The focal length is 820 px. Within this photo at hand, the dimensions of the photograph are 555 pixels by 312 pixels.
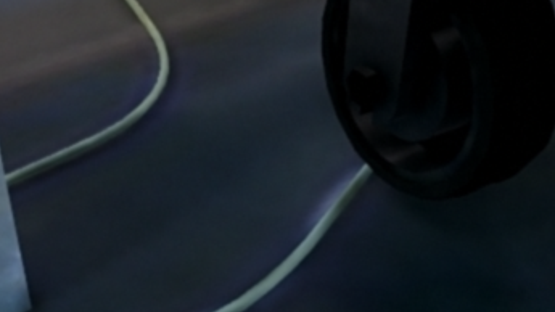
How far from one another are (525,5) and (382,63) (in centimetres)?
6.9

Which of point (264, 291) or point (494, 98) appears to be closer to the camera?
point (494, 98)

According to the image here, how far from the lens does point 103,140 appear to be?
54.2 centimetres

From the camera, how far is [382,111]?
1.431 feet

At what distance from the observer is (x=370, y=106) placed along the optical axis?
17.94 inches

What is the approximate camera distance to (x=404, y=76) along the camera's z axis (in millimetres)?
417

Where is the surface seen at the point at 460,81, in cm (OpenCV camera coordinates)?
(8.8, -3.6, 42.2)

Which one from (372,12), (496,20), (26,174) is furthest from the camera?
(26,174)

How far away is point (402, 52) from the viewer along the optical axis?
40.8cm

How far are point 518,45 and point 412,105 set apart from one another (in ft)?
0.20

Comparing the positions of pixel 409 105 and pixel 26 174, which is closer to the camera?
pixel 409 105

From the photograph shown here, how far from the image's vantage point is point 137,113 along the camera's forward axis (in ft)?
1.86

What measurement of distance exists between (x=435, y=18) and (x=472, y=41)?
0.04 m

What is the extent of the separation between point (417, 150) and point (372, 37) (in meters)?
0.09

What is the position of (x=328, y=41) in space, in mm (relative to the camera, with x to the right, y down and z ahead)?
(29, -66, 490)

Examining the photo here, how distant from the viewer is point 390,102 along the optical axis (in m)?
0.43

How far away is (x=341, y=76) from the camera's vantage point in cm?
49.4
